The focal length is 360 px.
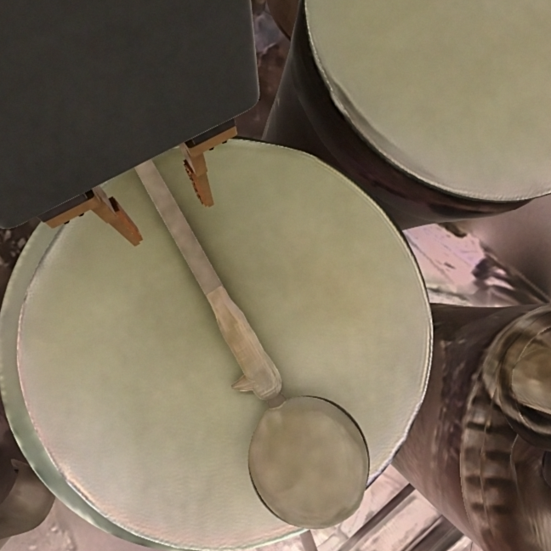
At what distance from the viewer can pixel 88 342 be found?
30.7 centimetres

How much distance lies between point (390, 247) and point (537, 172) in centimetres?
18.3

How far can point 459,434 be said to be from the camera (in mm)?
424

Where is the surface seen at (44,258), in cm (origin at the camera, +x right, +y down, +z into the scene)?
(-20.3, -1.4, 31.4)

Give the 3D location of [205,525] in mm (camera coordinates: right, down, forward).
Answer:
(-63, 223, 315)

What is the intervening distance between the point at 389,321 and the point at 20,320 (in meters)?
0.336

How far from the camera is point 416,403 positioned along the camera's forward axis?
36.4cm

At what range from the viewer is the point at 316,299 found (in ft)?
1.119

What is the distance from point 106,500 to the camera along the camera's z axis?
30.6 cm

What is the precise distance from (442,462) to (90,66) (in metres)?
0.523

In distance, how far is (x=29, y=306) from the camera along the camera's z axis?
1.013 feet

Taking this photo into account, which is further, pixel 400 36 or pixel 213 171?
pixel 400 36

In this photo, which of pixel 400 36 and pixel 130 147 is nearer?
pixel 130 147

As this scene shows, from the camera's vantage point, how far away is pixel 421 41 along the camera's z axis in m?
0.379

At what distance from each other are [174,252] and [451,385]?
371 millimetres

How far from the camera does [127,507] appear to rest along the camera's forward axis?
12.10 inches

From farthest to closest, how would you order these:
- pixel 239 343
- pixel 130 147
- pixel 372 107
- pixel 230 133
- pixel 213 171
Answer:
pixel 372 107
pixel 213 171
pixel 239 343
pixel 230 133
pixel 130 147
